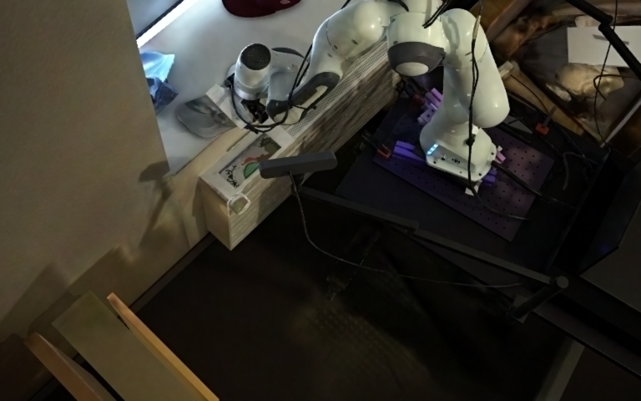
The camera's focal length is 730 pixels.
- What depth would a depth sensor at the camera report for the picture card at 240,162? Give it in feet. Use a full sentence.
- The picture card at 240,162 is at a depth of 7.4 ft.
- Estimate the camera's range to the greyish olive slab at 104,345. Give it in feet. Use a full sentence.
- The camera sees the greyish olive slab at 104,345 at a depth of 6.3 ft.
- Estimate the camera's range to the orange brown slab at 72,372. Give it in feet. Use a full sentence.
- Measured from the camera, the orange brown slab at 72,372 is 6.1 ft away.
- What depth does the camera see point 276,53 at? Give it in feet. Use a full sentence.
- From the viewpoint of this photo, point 276,53 is 5.8 ft away.
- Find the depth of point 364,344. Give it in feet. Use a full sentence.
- Point 364,344 sits 8.8 ft from the camera.
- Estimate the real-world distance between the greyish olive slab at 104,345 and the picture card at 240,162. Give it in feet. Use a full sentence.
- The 3D distance between the greyish olive slab at 104,345 and the picture card at 240,162 comes to 2.2 ft.
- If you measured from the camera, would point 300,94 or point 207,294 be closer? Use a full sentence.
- Between point 300,94 and point 207,294, the one closer to the camera is point 300,94.
